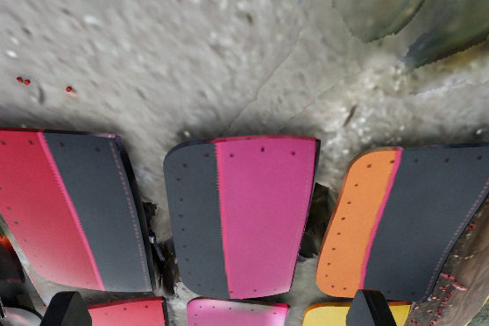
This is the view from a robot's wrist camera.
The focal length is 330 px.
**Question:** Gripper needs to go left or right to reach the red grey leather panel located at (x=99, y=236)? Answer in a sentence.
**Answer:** Relative to the gripper, the red grey leather panel located at (x=99, y=236) is on the left.

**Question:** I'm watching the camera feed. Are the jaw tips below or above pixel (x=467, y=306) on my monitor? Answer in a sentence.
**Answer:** The jaw tips appear above pixel (x=467, y=306) in the 2D image.

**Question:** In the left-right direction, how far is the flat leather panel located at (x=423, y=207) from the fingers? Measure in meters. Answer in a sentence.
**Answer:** Taken left-right from the claw, the flat leather panel located at (x=423, y=207) is located 0.102 meters right.

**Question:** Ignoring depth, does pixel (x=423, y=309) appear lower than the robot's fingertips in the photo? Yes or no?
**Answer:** Yes.

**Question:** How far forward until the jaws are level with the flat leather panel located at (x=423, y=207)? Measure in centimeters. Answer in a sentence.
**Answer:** The forward distance from the fingertips along the gripper's axis to the flat leather panel located at (x=423, y=207) is 5.1 centimeters.

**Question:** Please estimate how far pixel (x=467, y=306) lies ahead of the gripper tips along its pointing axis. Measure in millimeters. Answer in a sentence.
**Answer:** Counting only the direction the gripper points, pixel (x=467, y=306) is ahead of the jaw tips by 85 millimeters.

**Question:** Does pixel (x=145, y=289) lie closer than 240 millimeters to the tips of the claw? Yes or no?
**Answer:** Yes

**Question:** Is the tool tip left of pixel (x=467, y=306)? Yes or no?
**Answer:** Yes

